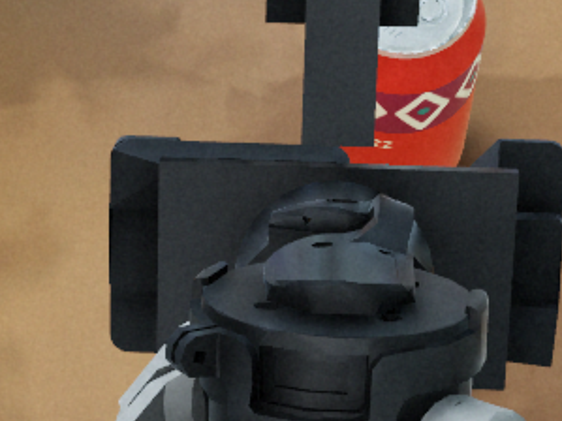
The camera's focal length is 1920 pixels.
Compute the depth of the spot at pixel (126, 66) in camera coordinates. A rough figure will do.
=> ~34 inches.
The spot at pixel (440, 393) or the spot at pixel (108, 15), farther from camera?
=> The spot at pixel (108, 15).
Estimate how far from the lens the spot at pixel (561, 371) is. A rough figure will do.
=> ~31 inches.
